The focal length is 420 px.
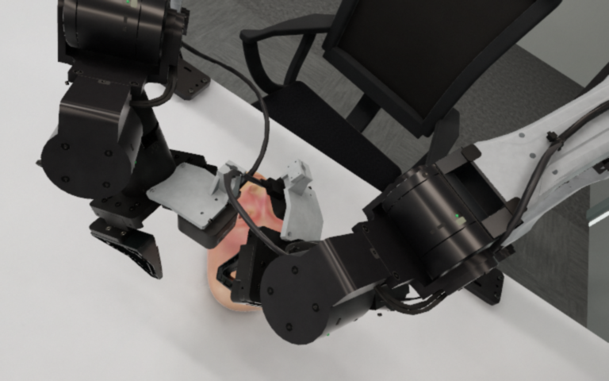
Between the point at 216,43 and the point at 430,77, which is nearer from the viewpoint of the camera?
the point at 430,77

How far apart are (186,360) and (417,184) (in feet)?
1.205

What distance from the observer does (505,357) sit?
2.161 ft

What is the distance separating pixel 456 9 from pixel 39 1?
89.1 cm

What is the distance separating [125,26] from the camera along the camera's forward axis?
0.306m

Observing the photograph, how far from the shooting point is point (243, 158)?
0.703m

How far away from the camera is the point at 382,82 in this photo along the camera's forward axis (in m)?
1.232

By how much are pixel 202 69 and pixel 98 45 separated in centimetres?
170.6

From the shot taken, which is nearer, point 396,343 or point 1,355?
point 1,355

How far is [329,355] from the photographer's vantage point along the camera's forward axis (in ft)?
1.856

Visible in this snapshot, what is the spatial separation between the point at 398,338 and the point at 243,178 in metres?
0.377

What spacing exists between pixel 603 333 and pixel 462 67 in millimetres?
1411

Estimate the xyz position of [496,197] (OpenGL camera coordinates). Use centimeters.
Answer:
(13.1, -0.5, -28.8)

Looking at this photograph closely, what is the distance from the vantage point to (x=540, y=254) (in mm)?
2007

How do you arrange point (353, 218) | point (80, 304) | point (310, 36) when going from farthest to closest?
point (310, 36) → point (353, 218) → point (80, 304)

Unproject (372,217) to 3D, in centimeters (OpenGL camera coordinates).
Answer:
(5.1, -2.1, -32.0)

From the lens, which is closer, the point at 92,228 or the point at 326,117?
the point at 92,228

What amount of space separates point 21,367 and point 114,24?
374 mm

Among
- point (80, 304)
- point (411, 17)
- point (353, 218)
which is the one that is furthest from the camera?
point (411, 17)

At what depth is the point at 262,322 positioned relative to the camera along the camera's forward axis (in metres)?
0.560

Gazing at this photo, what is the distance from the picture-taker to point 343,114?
6.860 feet

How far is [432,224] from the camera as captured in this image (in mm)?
284

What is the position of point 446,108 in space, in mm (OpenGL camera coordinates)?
(372, 215, -1108)
